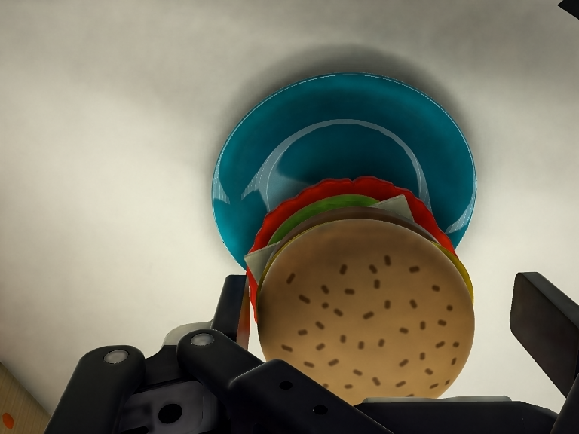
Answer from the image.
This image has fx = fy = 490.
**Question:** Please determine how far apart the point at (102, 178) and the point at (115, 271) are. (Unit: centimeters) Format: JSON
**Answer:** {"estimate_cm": 4.5}

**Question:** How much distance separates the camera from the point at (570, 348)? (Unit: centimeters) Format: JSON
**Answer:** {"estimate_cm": 12.7}

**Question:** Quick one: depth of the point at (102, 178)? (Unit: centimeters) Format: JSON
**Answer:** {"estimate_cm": 18.9}

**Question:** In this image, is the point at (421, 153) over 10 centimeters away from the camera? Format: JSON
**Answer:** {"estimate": true}

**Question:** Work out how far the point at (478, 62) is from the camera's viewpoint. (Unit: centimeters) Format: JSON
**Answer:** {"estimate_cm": 16.9}

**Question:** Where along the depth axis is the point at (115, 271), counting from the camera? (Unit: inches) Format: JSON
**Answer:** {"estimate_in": 8.4}

